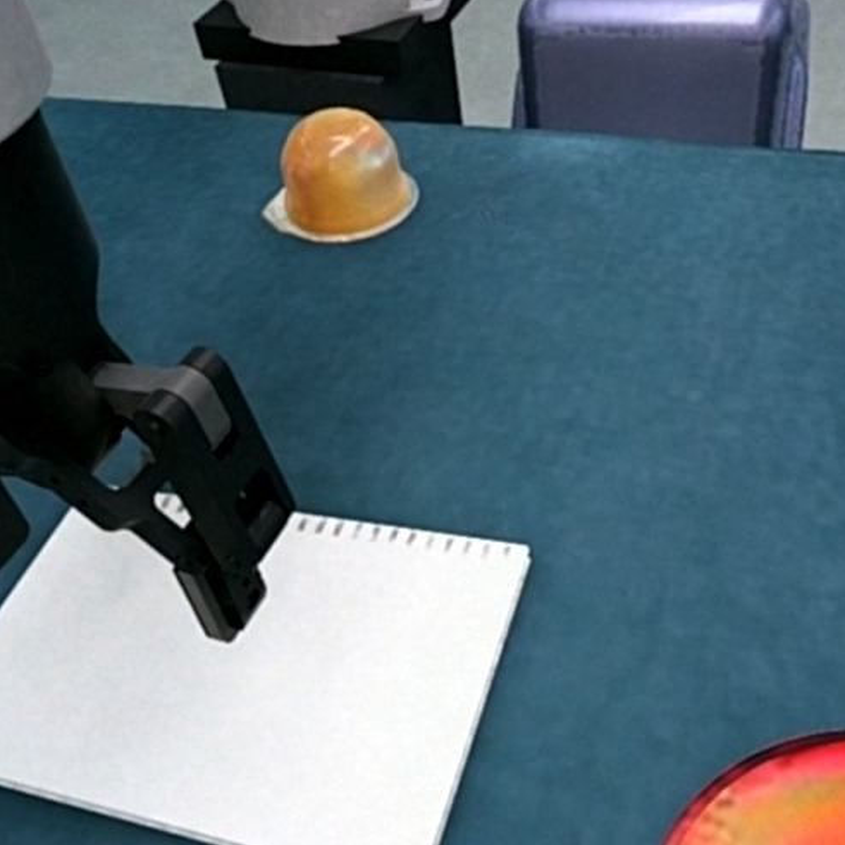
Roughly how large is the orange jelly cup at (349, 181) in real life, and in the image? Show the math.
True size ≈ 8.3 cm
Endpoints: (282, 158), (416, 204)
Apparent size = √((416 − 282)² + (204 − 158)²) = 142 px
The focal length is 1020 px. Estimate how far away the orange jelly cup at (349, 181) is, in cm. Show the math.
Distance = focal length × true size / apparent size = 1020 × 8.3 / 142 = 59.6 cm
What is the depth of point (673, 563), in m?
0.435
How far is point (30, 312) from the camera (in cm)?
23.0
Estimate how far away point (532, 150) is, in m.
0.670
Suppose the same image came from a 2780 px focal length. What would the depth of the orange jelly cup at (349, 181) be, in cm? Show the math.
Distance = focal length × true size / apparent size = 2780 × 8.3 / 142 = 162.5 cm
